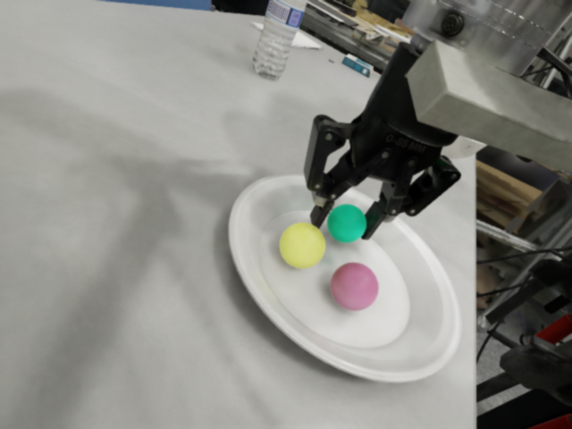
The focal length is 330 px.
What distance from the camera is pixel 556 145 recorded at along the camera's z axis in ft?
0.549

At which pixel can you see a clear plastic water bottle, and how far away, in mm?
(284, 15), 559 mm

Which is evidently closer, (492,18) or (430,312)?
(492,18)

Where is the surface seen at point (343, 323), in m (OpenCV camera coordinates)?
(0.047, 0.089, 0.267)

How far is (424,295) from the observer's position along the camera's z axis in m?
0.317

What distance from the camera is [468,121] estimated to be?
0.157m

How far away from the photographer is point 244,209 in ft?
0.936

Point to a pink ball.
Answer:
(355, 296)

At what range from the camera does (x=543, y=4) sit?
0.576 feet

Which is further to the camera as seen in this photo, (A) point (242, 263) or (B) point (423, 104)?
(A) point (242, 263)

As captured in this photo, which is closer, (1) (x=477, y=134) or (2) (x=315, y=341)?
(1) (x=477, y=134)

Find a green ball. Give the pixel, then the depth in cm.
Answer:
(340, 228), 32.1 cm

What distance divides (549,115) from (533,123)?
0.068 ft

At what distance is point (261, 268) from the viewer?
10.77 inches

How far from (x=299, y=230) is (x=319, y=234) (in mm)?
18

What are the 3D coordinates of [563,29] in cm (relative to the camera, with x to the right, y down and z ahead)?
(100.9, -67.1, 119.6)

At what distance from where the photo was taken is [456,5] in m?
0.187

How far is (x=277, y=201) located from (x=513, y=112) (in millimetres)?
215

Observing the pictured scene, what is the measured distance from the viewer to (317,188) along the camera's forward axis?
0.931ft

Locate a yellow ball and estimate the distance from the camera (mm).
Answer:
[303,244], 267 mm

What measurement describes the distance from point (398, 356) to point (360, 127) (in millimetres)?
174
